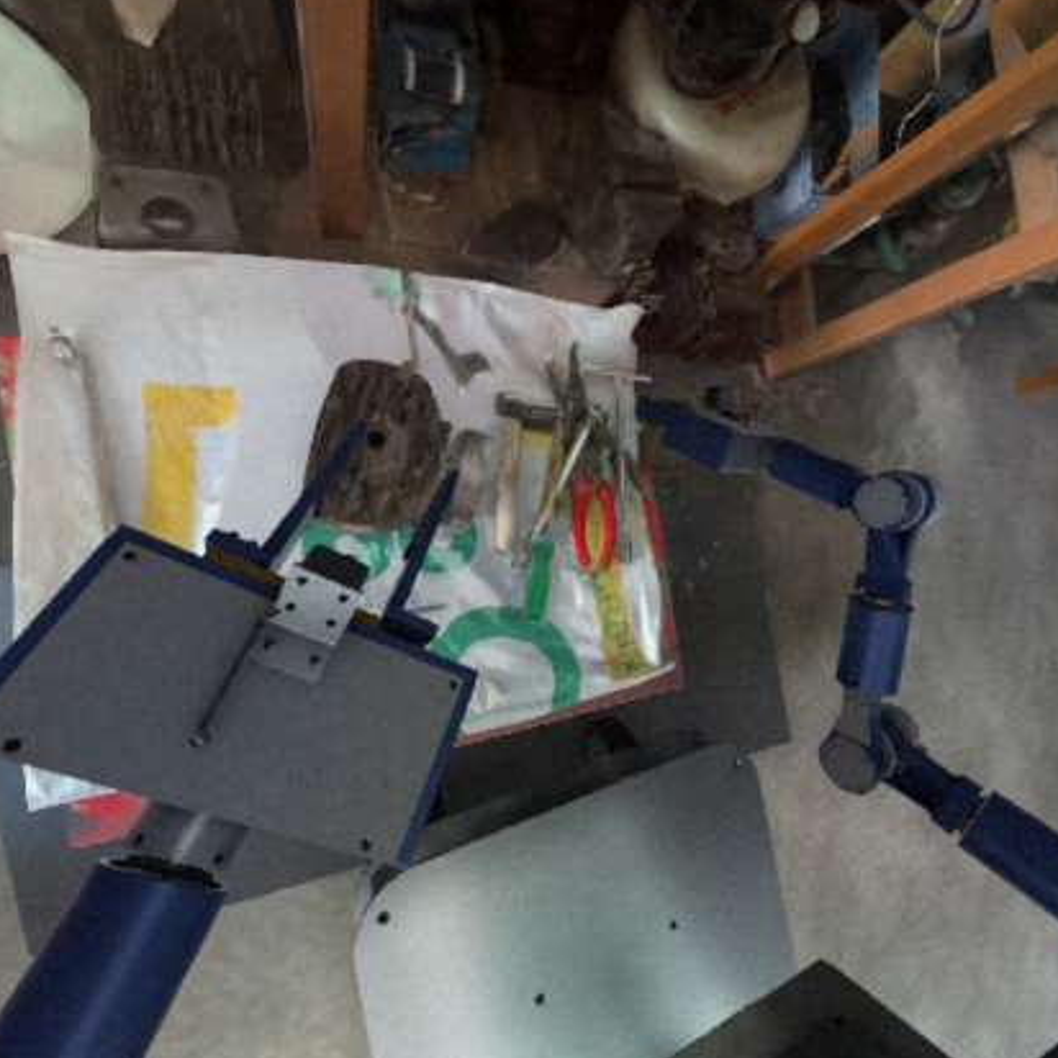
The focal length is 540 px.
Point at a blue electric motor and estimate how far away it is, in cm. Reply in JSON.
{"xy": [440, 96], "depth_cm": 62.1}
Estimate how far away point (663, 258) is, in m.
0.81
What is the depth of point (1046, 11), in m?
0.74
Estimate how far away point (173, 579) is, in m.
0.21
